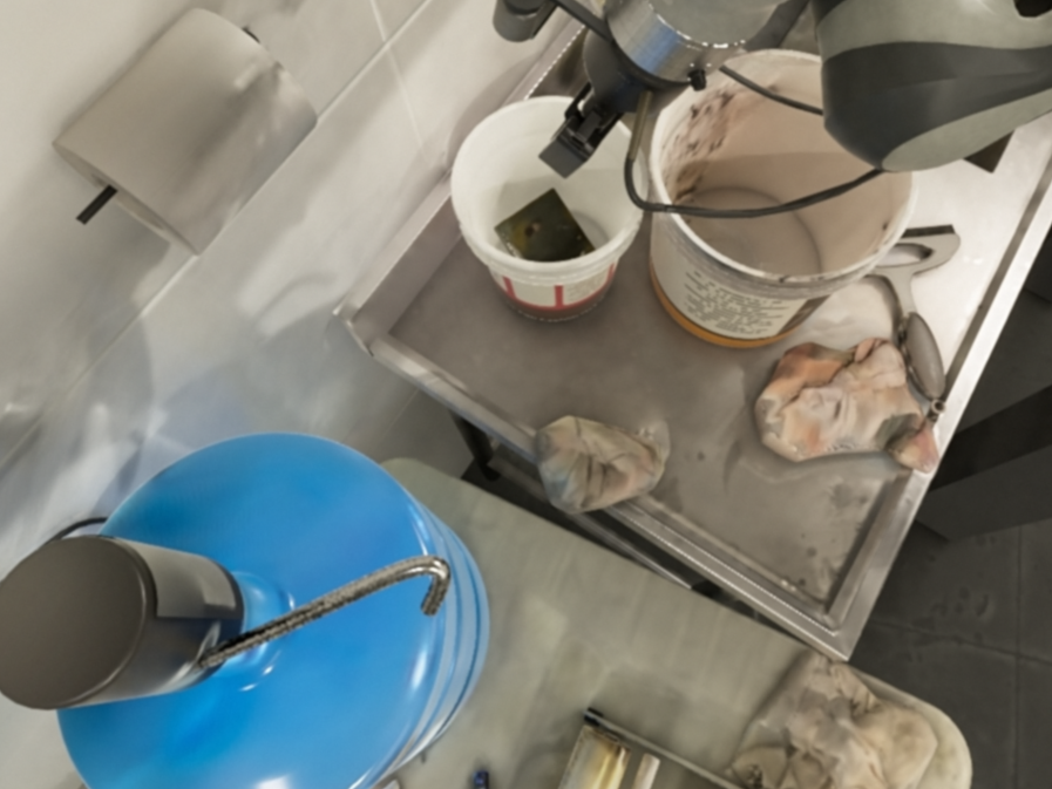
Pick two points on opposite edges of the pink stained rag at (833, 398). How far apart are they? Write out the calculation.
True span ≈ 16.7 cm
Edge pixels: (763, 391), (920, 407)
Span in pixels = sqrt((920 - 763)^2 + (407 - 391)^2) = 158 px
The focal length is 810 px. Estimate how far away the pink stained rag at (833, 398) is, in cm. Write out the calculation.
Distance from the camera = focal length * true span / span in pixels = 810 * 16.7 / 158 = 85.6 cm
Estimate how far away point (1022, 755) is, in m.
1.502
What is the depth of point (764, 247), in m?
0.926
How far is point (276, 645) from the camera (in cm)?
51.4
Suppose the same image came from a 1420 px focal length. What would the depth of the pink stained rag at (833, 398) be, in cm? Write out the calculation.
Distance from the camera = focal length * true span / span in pixels = 1420 * 16.7 / 158 = 150.1 cm
